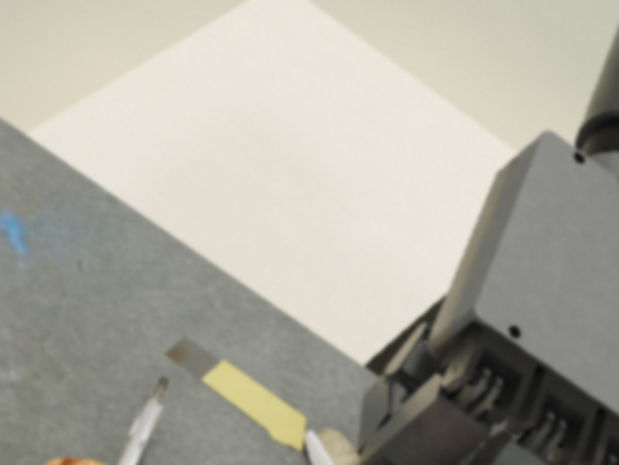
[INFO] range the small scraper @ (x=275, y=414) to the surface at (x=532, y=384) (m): 0.196
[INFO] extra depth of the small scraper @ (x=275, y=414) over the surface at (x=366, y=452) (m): 0.147
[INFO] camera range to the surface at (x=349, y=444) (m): 0.799
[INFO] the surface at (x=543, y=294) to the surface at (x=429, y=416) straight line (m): 0.064
